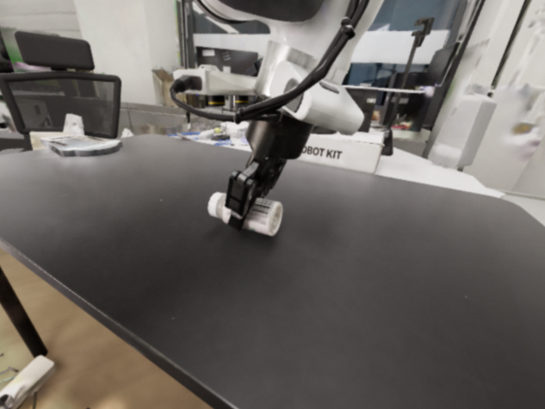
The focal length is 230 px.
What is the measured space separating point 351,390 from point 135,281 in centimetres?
23.9

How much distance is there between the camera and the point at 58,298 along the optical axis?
1020mm

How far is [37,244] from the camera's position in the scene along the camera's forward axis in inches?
11.54

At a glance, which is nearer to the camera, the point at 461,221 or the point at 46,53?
the point at 461,221

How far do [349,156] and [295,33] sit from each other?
1.914 feet

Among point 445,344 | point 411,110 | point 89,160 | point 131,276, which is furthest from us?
point 411,110

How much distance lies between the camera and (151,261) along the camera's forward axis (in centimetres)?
28.8

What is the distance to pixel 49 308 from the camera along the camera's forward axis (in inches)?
38.16

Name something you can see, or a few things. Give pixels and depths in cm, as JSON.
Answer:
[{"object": "white bottle", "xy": [269, 212], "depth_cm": 31.0}]

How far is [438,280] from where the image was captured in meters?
0.315

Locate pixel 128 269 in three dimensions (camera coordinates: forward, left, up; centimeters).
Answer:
(27.1, 18.0, -8.1)

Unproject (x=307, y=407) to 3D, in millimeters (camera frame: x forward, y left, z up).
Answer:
(173, -24, -150)

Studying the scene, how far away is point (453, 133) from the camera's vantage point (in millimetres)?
899

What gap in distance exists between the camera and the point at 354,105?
21.0 centimetres

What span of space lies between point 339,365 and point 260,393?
0.236 feet

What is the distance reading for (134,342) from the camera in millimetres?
206

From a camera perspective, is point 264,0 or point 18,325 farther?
point 18,325

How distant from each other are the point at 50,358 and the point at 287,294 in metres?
1.110
